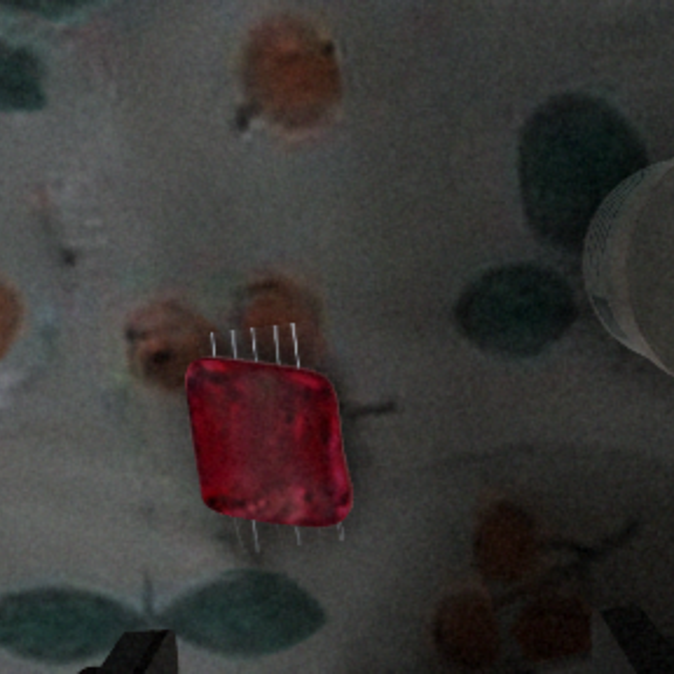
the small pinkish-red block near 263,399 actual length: 2.1 inches
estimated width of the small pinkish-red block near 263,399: 1.4 inches
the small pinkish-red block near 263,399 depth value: 8.7 inches
